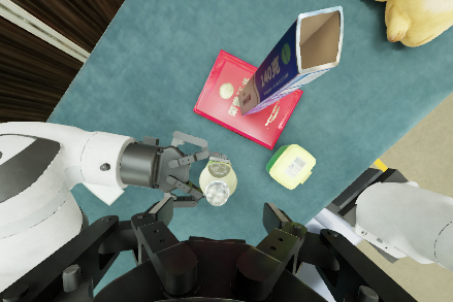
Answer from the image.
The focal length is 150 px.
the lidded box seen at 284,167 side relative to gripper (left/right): right
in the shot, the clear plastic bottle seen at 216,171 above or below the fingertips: above
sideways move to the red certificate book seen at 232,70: 3 cm to the right
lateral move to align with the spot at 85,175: 19 cm to the left
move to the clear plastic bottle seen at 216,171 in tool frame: 0 cm to the left / 2 cm up / 8 cm forward
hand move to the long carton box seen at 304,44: 11 cm to the right / 18 cm up / 7 cm forward
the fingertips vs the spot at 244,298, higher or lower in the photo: higher
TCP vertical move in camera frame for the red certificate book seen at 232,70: up
